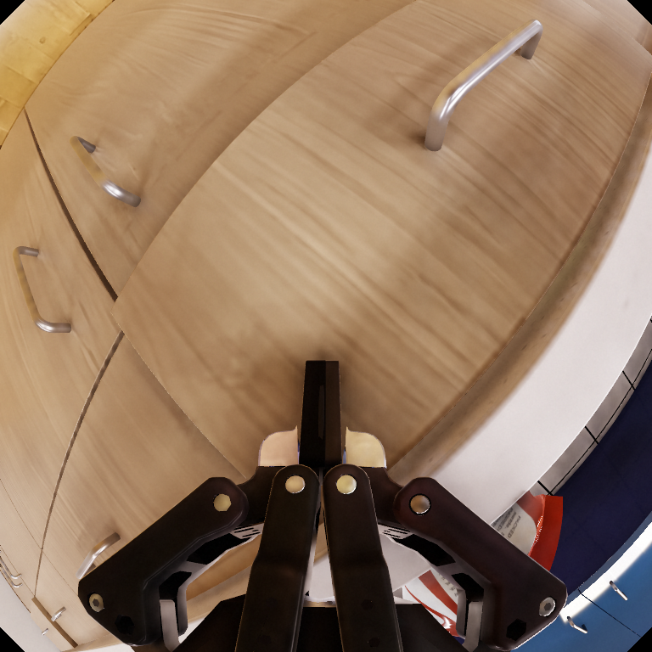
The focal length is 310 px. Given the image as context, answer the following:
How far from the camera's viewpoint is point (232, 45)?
0.15 meters

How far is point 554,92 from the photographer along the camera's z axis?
9.4 cm

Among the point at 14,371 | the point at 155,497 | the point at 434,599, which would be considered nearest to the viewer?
the point at 434,599

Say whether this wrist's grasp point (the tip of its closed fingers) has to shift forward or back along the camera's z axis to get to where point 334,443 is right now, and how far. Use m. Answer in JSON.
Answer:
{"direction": "back", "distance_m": 0.030}

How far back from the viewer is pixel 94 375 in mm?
164

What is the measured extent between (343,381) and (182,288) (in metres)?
0.08

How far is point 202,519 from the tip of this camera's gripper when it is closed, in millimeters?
64

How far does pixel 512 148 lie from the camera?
101mm

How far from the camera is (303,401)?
0.09 meters

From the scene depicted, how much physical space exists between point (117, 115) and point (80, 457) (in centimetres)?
27.9

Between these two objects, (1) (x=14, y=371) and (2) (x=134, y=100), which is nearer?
(2) (x=134, y=100)

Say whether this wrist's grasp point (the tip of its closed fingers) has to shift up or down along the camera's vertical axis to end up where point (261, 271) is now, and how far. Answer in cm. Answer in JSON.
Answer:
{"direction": "up", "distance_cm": 4.0}

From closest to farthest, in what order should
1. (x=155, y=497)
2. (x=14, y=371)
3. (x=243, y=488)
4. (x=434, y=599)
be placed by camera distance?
(x=243, y=488), (x=434, y=599), (x=155, y=497), (x=14, y=371)

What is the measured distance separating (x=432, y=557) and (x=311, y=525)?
42 millimetres

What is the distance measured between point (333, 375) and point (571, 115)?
6.86 inches

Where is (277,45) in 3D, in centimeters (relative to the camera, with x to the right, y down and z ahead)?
(-3.3, -18.7, 14.1)

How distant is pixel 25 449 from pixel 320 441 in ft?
1.17

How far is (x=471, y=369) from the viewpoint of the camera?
0.347 ft

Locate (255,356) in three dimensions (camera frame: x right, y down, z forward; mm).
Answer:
(-28, 12, 122)

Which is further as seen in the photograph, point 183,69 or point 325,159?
point 183,69

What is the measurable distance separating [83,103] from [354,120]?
0.998 ft

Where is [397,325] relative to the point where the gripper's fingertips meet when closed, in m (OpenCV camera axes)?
(0.028, -0.018, 0.002)

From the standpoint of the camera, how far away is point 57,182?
0.18 metres

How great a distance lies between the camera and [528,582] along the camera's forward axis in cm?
4.3

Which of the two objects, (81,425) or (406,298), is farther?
(81,425)

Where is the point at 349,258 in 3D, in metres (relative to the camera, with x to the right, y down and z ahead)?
(0.009, -0.026, 0.115)

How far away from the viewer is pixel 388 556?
97mm
